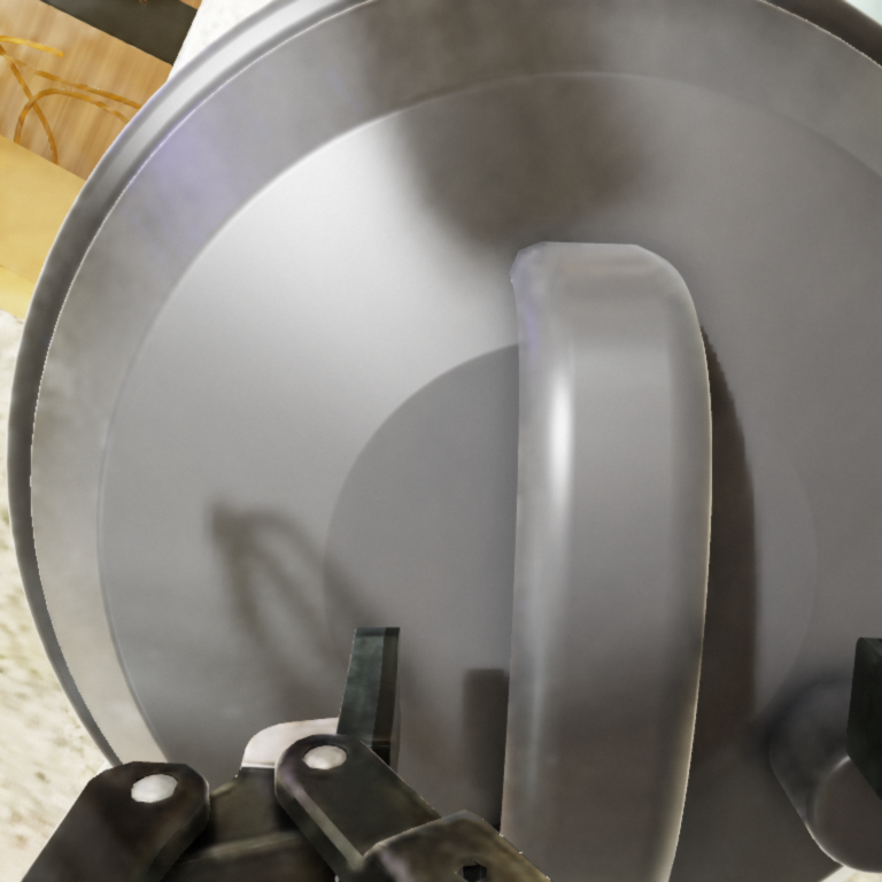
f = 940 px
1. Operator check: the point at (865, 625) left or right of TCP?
right
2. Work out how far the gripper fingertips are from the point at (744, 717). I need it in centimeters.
5
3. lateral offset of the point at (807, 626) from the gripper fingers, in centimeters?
right: 4
